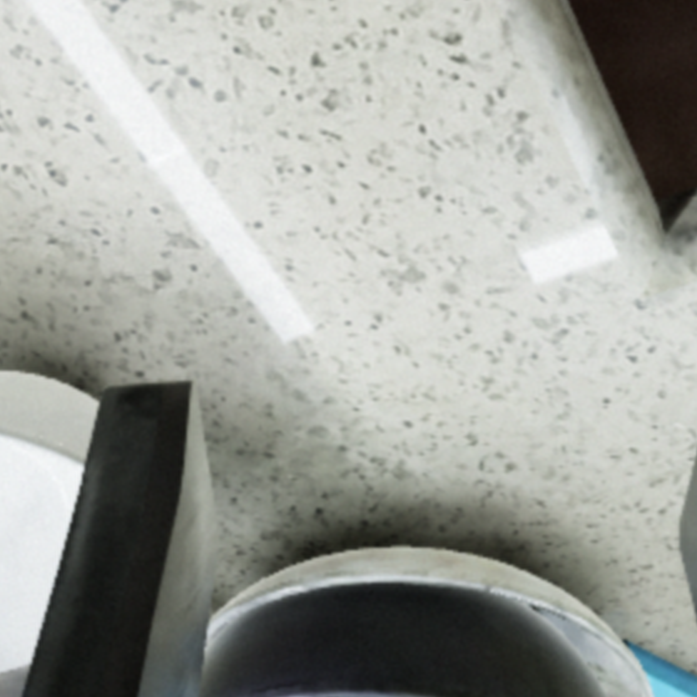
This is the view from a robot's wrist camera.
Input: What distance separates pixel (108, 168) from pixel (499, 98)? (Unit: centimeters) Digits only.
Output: 10.7
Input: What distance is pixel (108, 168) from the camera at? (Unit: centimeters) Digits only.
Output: 29.1
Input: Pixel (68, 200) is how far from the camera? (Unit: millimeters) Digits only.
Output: 300
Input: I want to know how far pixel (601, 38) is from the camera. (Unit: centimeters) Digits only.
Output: 46.4
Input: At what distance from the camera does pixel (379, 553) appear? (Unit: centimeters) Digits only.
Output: 37.0
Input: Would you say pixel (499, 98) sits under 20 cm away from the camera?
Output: No.
